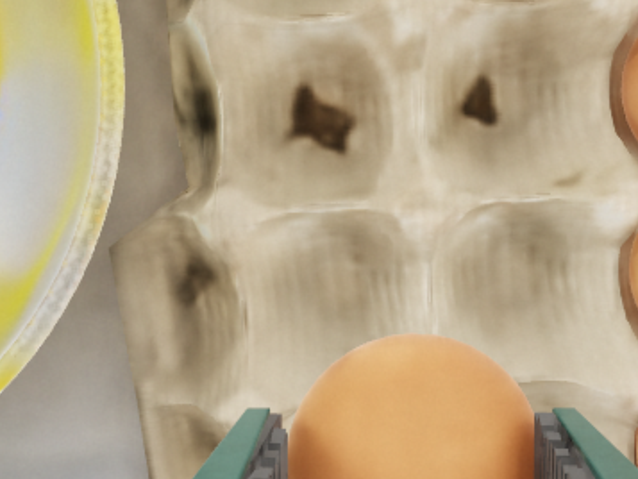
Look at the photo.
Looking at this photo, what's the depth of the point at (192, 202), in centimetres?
That's 28.0 centimetres.

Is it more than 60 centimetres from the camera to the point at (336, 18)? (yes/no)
No

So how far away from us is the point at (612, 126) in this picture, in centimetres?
The point at (612, 126) sits about 26.9 centimetres away.

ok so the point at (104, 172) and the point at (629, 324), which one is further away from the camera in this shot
It's the point at (629, 324).

